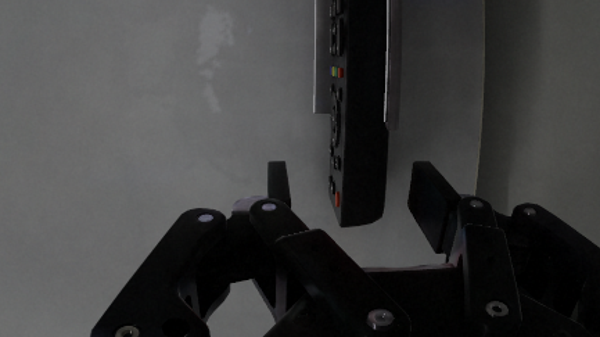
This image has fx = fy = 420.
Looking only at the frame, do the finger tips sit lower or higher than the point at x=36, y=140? Lower.
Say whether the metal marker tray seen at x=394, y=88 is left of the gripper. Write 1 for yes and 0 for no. 0
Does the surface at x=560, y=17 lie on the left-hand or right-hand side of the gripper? Right.
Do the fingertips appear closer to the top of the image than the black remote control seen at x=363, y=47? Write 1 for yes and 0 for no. 0.
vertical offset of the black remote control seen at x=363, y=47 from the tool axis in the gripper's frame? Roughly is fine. 2 inches up.
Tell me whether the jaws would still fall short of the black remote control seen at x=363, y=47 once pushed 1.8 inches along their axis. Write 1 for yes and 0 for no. 0
